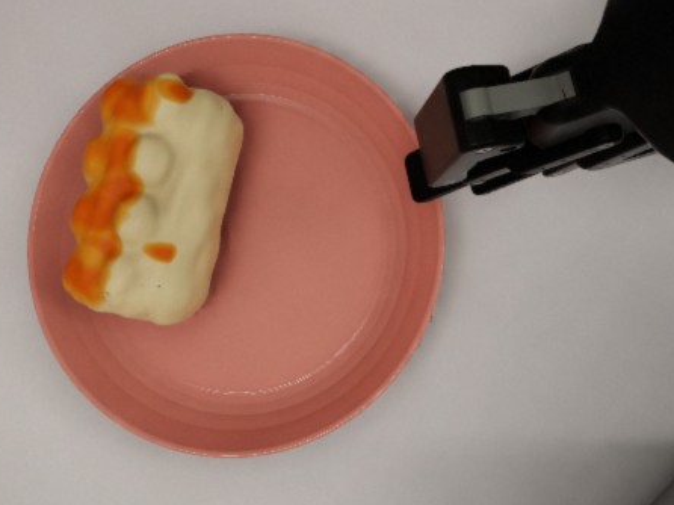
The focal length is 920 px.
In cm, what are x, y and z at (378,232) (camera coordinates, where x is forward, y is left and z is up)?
(44.1, -2.0, 1.0)

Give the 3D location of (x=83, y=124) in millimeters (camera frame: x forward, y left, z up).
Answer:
(443, 123, 62)

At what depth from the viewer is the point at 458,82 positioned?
293 mm

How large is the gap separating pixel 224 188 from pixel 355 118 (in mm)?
73

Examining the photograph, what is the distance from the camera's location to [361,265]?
0.440 m

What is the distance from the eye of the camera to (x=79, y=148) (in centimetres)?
44.7

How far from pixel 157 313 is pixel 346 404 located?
0.094 metres

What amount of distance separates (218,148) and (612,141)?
6.87 inches

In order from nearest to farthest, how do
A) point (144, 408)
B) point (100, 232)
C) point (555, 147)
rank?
point (555, 147), point (100, 232), point (144, 408)

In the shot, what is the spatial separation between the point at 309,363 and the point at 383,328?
39 mm

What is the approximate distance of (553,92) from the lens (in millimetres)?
297

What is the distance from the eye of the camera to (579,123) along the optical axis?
301 millimetres

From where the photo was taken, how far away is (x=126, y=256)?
0.398m

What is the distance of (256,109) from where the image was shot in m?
0.455

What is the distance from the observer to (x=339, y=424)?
1.344 feet

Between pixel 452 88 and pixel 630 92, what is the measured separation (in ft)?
0.175

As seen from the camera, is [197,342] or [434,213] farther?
[197,342]

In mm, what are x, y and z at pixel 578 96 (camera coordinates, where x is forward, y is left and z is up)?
(289, -74, 48)

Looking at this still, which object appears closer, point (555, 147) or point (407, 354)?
point (555, 147)

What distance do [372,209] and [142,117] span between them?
11.7 centimetres

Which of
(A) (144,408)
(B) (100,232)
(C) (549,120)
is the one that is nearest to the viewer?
(C) (549,120)

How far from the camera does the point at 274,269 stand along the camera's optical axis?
1.460ft

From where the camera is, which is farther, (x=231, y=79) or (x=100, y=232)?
(x=231, y=79)
